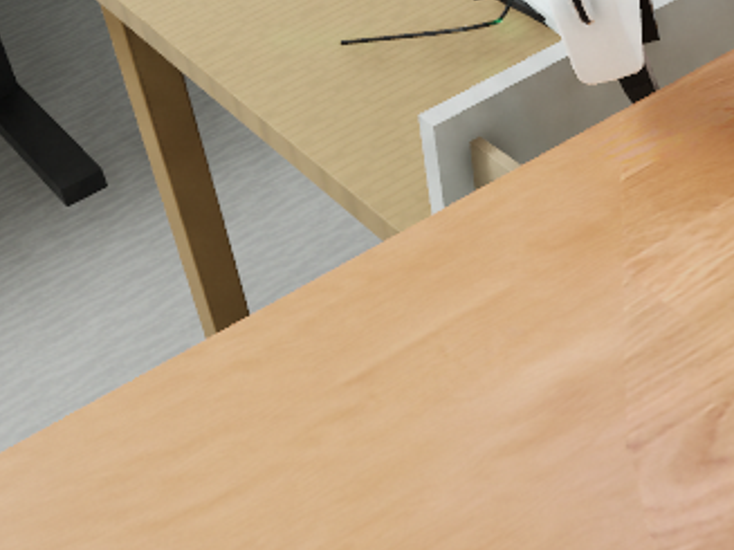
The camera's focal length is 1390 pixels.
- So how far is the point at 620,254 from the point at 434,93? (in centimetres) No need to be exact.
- 42 centimeters
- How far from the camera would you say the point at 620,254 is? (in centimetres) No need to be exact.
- 72 centimeters
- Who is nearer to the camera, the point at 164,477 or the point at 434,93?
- The point at 164,477
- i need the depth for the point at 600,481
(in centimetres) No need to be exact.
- 61 centimeters
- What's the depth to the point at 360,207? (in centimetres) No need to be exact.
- 103 centimeters
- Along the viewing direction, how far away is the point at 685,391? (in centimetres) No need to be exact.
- 65 centimeters
